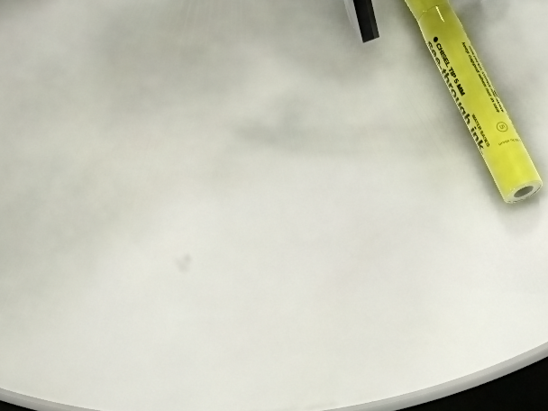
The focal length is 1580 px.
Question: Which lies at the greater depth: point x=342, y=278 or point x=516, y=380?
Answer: Point x=516, y=380, by depth.

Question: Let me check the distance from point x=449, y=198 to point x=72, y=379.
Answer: My estimate is 0.173m.

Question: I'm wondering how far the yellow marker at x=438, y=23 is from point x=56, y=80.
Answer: ~0.170m

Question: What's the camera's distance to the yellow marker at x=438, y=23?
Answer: About 0.672m from the camera.

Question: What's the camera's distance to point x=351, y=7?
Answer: Depth: 0.664m.

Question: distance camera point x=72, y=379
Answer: Its depth is about 0.643m.

